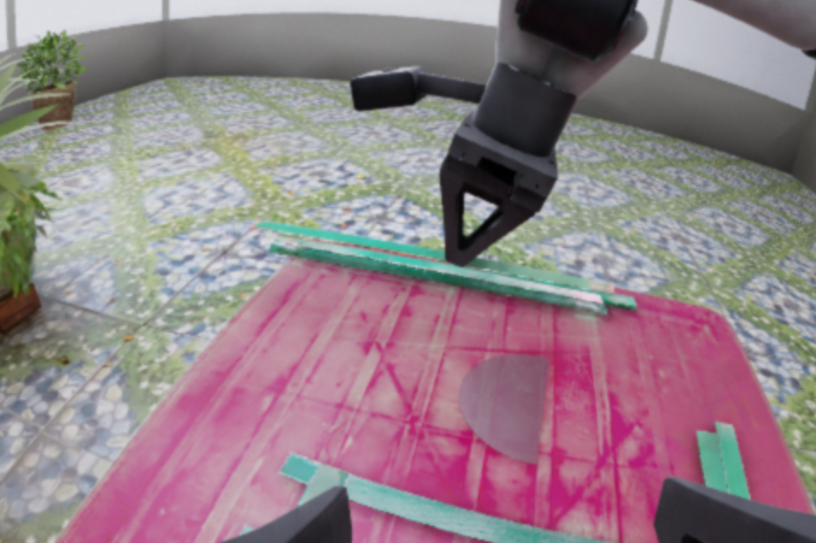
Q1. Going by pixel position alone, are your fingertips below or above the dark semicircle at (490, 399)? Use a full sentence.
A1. In the image, the fingertips are below the dark semicircle at (490, 399).

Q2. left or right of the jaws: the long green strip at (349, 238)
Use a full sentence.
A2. The long green strip at (349, 238) lies to the gripper's left.

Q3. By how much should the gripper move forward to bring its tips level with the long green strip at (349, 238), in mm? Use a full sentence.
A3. The forward offset of the long green strip at (349, 238) from the gripper's fingertips along the gripper's pointing direction is 288 mm.

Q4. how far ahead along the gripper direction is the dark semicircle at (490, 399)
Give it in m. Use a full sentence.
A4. The forward distance from the fingertips along the tool axis to the dark semicircle at (490, 399) is 0.193 m.

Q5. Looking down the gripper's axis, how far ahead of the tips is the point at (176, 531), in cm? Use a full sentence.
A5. To be level with the point at (176, 531), the gripper must still advance 7.6 cm.

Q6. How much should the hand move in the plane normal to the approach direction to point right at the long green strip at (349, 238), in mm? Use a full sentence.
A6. Aligning the claw with the long green strip at (349, 238) in gripper coordinates takes 91 mm to the left and 27 mm up.

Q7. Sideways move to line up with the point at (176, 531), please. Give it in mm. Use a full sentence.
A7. The off-center distance of the point at (176, 531) from the gripper centerline is 146 mm to the left.

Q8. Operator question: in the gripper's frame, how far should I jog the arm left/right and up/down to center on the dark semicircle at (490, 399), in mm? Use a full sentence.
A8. To center the dark semicircle at (490, 399) on the tool axis, the gripper moves 12 mm to the right and 62 mm down.

